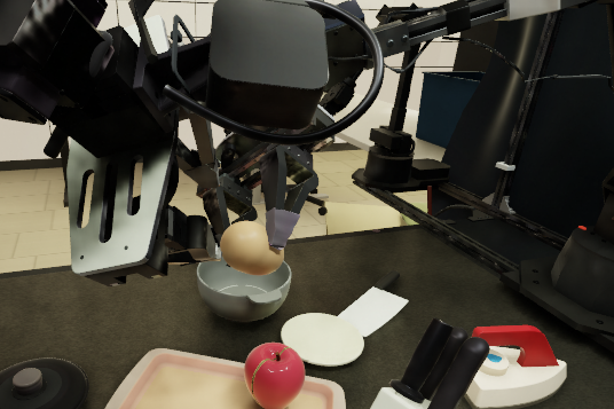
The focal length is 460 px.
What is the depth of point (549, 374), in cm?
48.2
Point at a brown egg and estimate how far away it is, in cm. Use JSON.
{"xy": [248, 252], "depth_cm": 34.9}
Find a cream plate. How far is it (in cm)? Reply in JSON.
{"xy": [317, 329], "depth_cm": 57.8}
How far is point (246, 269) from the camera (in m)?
0.360
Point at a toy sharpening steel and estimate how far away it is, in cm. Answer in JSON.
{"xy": [440, 329], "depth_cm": 29.9}
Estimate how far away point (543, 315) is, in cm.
62.5
